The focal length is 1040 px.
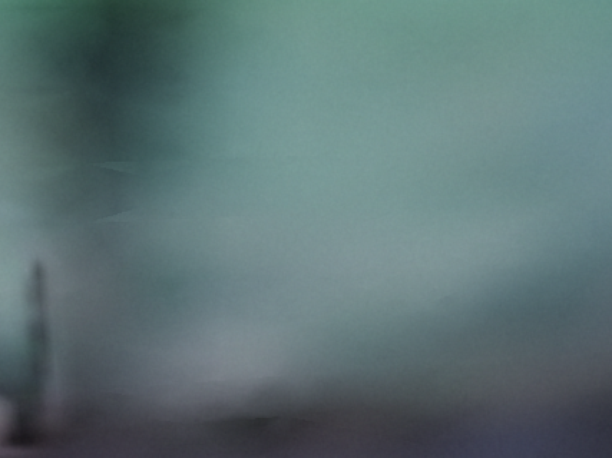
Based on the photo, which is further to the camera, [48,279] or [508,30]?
[48,279]

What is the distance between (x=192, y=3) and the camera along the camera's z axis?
559 mm

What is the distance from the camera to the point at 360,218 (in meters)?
0.679

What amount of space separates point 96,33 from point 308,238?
201mm

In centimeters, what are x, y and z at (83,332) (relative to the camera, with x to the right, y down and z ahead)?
(-14.9, 7.0, 69.3)

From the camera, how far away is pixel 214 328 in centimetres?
71.5

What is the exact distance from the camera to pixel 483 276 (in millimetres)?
736

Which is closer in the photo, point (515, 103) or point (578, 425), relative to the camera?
point (515, 103)

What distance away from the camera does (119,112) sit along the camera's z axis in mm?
592

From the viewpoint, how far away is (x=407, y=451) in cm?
84.7

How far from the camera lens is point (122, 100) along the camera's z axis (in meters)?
0.588

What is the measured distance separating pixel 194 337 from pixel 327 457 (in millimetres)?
183

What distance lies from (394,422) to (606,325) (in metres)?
0.180

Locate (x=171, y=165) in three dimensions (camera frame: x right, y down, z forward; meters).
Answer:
(-0.081, -0.038, 0.622)

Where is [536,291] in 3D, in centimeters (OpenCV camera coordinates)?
(16.8, 4.5, 75.7)

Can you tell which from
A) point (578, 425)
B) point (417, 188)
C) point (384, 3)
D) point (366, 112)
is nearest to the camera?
point (384, 3)

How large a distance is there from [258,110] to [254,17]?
0.200 ft

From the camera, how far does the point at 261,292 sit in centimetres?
70.3

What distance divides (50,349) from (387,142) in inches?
10.46

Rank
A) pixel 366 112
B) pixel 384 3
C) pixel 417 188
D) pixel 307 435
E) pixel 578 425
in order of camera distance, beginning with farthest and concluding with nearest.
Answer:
1. pixel 578 425
2. pixel 307 435
3. pixel 417 188
4. pixel 366 112
5. pixel 384 3

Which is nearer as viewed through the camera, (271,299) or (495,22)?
(495,22)

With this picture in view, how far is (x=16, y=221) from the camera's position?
24.61 inches

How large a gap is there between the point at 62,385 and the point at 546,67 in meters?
0.388
